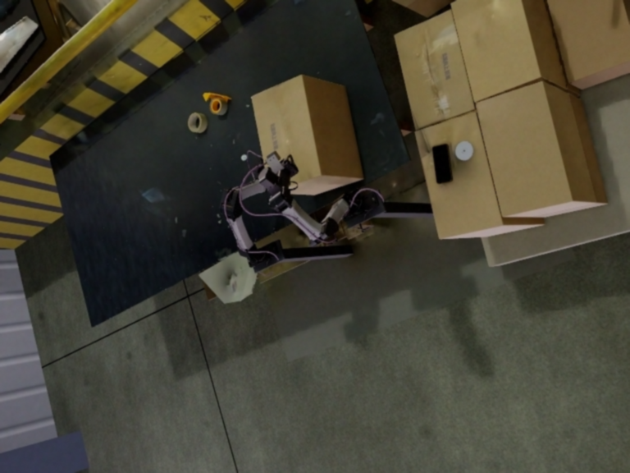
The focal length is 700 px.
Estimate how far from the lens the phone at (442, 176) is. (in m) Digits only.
3.02

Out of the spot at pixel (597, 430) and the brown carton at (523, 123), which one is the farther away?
spot at pixel (597, 430)

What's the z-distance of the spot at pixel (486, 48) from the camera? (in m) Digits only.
2.89

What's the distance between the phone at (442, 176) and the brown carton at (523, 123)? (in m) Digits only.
0.41

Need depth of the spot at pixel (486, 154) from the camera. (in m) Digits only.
2.92

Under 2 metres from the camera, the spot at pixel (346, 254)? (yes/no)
no

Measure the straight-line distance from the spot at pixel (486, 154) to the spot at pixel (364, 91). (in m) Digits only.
0.64

